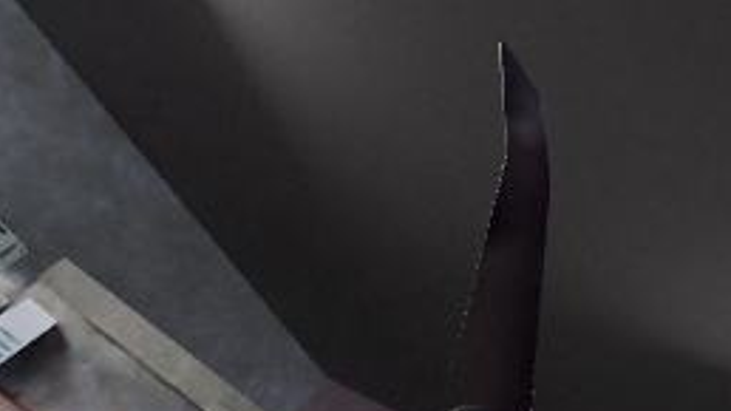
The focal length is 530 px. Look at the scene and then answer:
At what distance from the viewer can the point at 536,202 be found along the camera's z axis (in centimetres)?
16.4

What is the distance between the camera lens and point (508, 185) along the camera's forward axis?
167 millimetres

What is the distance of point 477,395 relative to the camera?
0.460ft

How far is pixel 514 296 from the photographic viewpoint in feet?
0.498

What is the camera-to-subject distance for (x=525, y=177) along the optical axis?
0.551 feet

